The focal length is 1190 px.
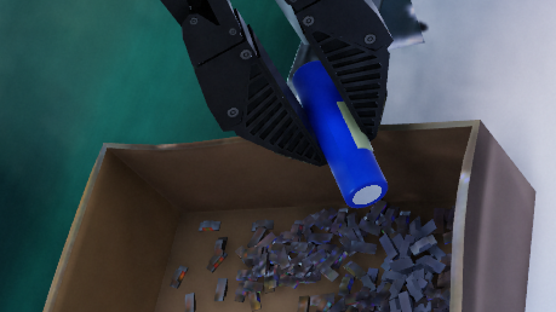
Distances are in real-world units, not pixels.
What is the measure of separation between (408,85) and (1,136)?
0.293m

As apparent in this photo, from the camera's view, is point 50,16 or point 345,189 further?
point 50,16

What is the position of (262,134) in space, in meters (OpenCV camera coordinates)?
(-0.006, -0.009, 0.489)

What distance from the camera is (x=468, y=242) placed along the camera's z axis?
502mm

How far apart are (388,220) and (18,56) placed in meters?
0.345

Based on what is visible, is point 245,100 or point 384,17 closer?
point 245,100

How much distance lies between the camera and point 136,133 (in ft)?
2.437

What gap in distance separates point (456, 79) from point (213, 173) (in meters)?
0.144

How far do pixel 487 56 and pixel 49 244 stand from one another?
0.939ft

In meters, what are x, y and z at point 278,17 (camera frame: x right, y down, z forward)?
(0.000, -0.087, 0.745)

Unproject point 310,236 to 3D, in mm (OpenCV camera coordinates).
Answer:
(17, 42, 621)

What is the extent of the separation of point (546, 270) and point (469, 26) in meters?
0.165

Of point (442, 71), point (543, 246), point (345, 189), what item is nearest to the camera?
point (345, 189)

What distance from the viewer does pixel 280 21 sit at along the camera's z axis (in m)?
0.742

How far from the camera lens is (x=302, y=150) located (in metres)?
0.498

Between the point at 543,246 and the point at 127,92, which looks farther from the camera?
the point at 127,92

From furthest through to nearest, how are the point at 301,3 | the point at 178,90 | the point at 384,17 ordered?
1. the point at 178,90
2. the point at 384,17
3. the point at 301,3

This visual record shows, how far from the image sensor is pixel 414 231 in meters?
0.590

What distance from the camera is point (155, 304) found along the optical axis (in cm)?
64.7

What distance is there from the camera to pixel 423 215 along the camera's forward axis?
60.4cm

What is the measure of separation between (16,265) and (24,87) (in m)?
0.144

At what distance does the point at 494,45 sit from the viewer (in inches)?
25.55

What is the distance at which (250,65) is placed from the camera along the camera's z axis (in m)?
0.465
